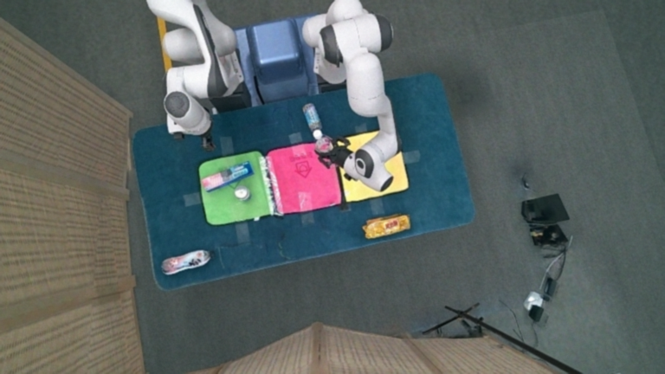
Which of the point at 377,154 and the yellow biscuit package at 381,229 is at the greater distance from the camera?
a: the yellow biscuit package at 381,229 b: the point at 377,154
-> a
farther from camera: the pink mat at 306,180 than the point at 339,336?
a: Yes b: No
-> b
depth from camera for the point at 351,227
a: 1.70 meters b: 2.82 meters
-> a
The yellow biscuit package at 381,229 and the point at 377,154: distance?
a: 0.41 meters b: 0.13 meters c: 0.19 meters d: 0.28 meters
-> a
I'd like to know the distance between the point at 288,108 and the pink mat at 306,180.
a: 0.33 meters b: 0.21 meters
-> a
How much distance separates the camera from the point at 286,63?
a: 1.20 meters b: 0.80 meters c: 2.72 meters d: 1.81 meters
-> d
